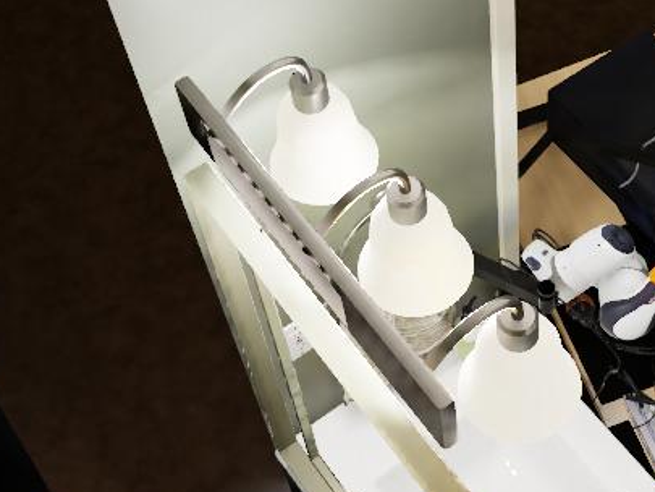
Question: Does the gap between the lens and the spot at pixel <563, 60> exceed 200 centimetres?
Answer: Yes.

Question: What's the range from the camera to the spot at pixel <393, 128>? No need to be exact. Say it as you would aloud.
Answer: Two hundred twenty-six centimetres.

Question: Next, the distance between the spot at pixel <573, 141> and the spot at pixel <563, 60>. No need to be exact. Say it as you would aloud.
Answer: One hundred sixty-six centimetres.

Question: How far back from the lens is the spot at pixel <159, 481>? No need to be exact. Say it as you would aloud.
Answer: Three hundred seventy-seven centimetres.

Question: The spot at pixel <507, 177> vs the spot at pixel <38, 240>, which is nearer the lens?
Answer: The spot at pixel <507, 177>.

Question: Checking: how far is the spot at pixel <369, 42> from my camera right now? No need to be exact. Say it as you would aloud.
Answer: Two hundred six centimetres.

